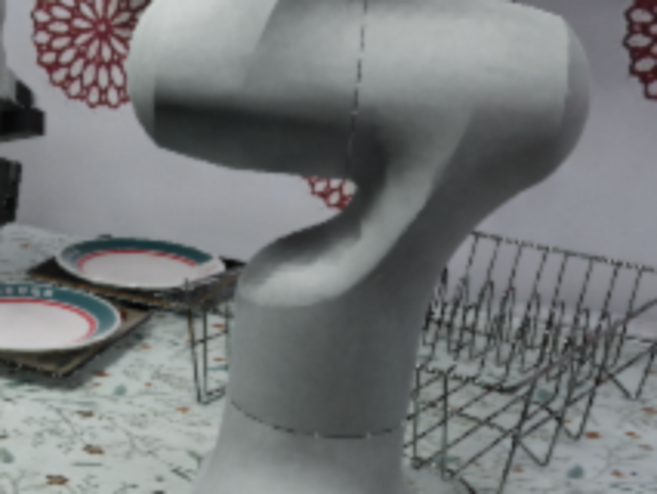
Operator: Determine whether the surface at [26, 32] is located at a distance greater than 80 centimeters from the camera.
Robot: yep
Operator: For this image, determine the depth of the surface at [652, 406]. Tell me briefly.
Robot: The surface at [652, 406] sits about 127 centimeters away.
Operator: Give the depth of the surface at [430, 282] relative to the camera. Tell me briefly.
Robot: Looks like 72 centimeters.
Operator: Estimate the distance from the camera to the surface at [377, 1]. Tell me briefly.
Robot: Maybe 68 centimeters.
